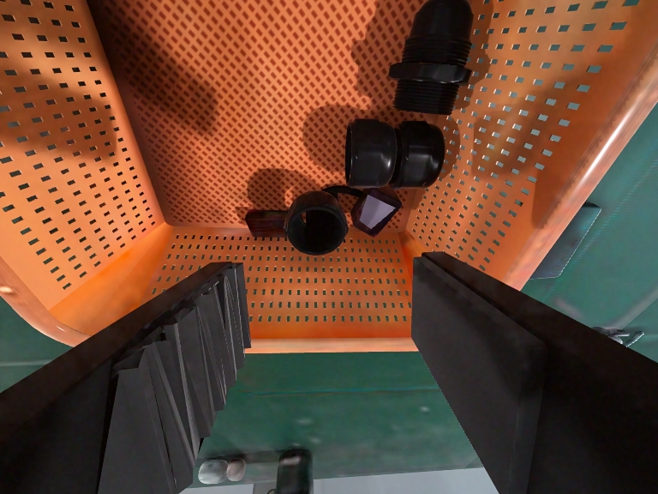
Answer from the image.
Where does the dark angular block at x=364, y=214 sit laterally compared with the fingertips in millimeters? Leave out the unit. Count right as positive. 26
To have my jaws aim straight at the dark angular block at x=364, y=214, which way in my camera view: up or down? up
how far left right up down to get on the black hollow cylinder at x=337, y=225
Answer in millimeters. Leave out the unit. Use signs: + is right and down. (7, -7)
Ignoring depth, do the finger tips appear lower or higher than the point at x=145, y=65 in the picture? lower
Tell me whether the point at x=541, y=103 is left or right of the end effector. right
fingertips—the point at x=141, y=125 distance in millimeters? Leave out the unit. 169
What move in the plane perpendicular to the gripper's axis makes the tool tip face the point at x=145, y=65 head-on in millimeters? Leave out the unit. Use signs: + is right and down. (-101, -100)
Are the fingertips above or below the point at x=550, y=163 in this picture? below
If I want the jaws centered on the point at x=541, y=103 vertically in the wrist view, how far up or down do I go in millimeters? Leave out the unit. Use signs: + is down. -69
